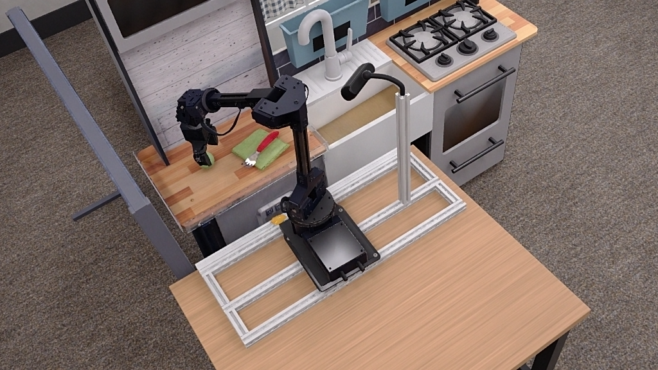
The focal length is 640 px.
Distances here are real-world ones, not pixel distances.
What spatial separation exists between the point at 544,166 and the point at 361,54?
2.572 feet

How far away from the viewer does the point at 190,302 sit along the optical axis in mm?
1334

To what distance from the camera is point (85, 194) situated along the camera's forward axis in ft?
7.406

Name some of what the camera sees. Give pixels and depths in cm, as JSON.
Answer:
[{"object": "red handled fork", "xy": [271, 137], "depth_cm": 157.3}, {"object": "oven door", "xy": [478, 115], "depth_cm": 188.3}, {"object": "tap spout", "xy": [304, 30], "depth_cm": 153.2}]

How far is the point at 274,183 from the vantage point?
5.036 feet

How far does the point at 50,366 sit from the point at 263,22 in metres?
1.177

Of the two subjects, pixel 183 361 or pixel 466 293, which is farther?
pixel 183 361

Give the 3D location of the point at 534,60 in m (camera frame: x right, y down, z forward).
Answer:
(0.791, -0.482, 2.456)

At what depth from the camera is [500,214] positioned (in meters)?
2.020

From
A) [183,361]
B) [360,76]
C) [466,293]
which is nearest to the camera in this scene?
[360,76]

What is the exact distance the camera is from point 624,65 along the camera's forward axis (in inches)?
93.90

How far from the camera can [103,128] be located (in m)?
2.462

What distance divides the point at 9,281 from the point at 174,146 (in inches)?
34.59

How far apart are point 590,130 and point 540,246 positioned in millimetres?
532

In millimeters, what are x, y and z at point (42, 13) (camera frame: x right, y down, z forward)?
(-1265, -758, 2809)

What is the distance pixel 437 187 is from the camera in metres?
1.435

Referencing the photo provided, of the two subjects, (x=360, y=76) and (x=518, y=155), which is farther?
(x=518, y=155)

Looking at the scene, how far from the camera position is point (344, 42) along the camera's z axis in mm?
1719
